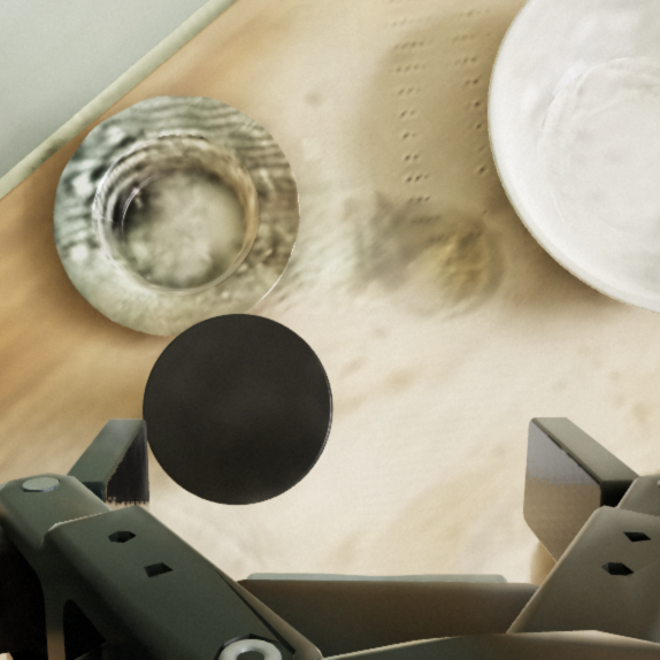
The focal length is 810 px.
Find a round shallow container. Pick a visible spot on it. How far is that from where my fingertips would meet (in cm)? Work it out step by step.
Where the fingertips would meet: at (335, 453), depth ≈ 16.8 cm
Round shallow container: at (215, 239), depth ≈ 33.1 cm
Ahead = object depth - fingertip depth = 33.1 - 16.8 = 16.3 cm
Right of the fingertips ≈ -3.9 cm
Down from the fingertips ≈ -6.2 cm
Total distance = √(ahead² + right² + down²) = √(16.3² + (-3.9)² + (-6.2)²) = 17.9 cm
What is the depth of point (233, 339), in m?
0.216
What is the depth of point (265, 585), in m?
0.089
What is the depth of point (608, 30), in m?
0.321
